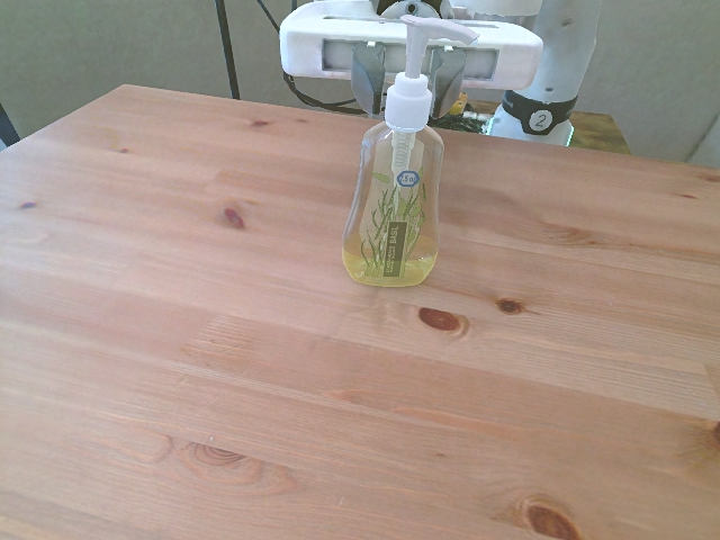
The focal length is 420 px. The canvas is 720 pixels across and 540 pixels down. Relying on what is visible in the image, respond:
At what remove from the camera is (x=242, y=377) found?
0.274 metres

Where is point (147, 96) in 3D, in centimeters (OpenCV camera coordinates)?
(-30.2, -24.8, 59.8)

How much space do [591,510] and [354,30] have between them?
344 mm

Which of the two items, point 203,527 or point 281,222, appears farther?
point 281,222

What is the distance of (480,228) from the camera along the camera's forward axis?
0.403 metres

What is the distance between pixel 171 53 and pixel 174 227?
740 mm

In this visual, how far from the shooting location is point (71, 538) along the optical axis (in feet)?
0.674

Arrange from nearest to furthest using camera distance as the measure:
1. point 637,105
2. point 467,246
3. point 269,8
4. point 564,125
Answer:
point 467,246
point 564,125
point 269,8
point 637,105

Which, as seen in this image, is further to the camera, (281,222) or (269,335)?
(281,222)

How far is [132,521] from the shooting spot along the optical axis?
0.695 feet

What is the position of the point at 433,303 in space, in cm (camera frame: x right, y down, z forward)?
(5.8, 2.6, 33.0)

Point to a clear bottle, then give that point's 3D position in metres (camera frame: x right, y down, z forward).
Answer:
(393, 244), at (0.024, -0.019, 0.309)

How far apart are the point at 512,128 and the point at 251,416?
67.6 cm

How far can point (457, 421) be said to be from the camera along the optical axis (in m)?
0.259

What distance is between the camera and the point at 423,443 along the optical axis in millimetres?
247

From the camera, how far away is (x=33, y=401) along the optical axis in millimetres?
256

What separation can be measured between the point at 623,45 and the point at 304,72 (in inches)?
42.33

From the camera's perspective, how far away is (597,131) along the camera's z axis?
929 mm
